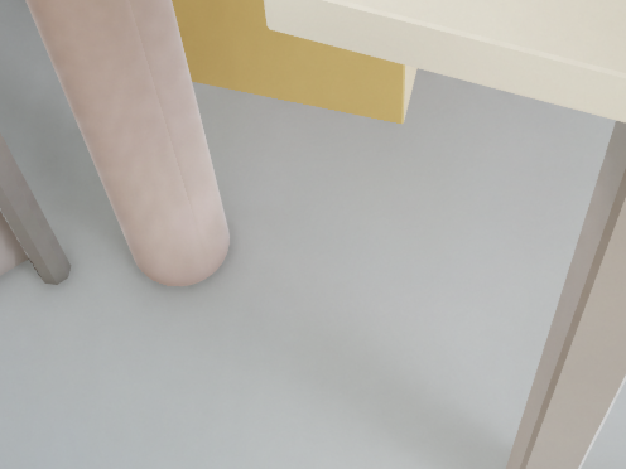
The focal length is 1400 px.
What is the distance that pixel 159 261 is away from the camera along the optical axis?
1.11 metres

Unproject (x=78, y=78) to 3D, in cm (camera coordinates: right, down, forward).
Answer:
(-14.2, -9.5, 85.7)

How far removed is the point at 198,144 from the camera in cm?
99.1

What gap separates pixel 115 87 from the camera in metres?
0.86

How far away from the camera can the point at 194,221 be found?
106.3 cm

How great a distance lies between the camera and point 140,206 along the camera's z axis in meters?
1.02

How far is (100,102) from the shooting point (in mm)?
879

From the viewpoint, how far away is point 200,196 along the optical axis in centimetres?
104.1

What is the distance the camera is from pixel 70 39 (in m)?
0.81

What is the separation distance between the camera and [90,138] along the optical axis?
3.088ft

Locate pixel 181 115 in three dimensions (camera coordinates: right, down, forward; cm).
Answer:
(-8.7, -7.9, 93.3)

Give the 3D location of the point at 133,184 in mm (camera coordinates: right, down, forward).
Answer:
(-126, -35, 985)
